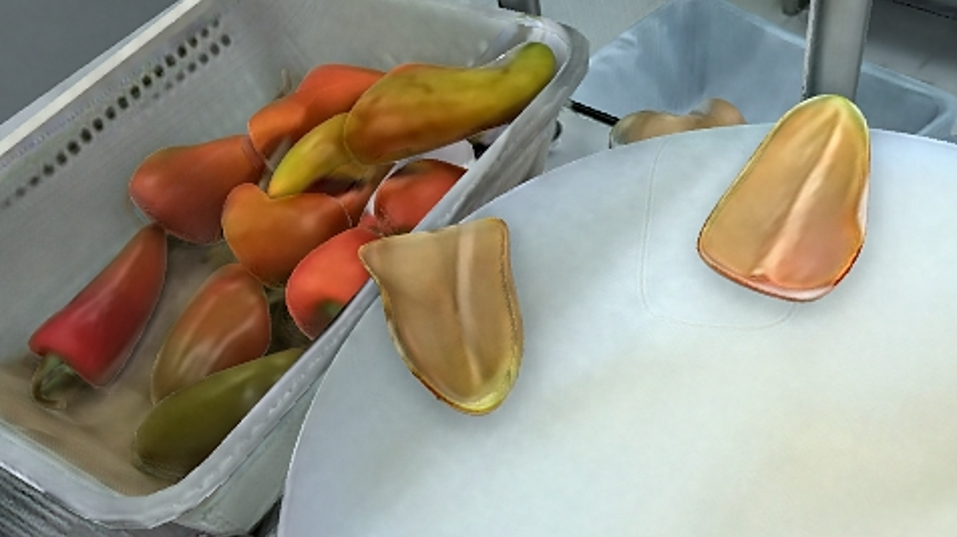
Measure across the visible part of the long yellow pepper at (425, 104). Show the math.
True size ≈ 12.8 cm
Edge pixels: (344, 132), (556, 61)
Apparent size = √((556 - 344)² + (132 - 61)²) = 224 px
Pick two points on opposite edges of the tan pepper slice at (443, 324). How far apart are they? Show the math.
True size ≈ 5.3 cm
Edge pixels: (390, 335), (520, 309)
Apparent size = √((520 - 390)² + (335 - 309)²) = 133 px
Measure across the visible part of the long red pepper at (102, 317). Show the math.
True size ≈ 4.4 cm
Edge pixels: (78, 292), (132, 349)
Apparent size = √((132 - 78)² + (349 - 292)²) = 79 px
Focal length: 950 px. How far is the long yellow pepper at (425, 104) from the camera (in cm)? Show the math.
Depth = focal length × true size / apparent size = 950 × 12.8 / 224 = 54.3 cm
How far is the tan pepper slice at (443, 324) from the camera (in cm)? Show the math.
Depth = focal length × true size / apparent size = 950 × 5.3 / 133 = 37.9 cm
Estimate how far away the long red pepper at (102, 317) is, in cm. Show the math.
Depth = focal length × true size / apparent size = 950 × 4.4 / 79 = 52.9 cm
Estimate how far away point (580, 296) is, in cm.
39.6
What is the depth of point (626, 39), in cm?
102.9
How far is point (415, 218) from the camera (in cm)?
49.1
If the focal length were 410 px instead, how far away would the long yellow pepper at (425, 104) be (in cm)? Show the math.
Depth = focal length × true size / apparent size = 410 × 12.8 / 224 = 23.4 cm
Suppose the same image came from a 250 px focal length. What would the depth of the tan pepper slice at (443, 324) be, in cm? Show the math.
Depth = focal length × true size / apparent size = 250 × 5.3 / 133 = 10.0 cm
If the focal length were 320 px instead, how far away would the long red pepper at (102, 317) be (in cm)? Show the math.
Depth = focal length × true size / apparent size = 320 × 4.4 / 79 = 17.8 cm
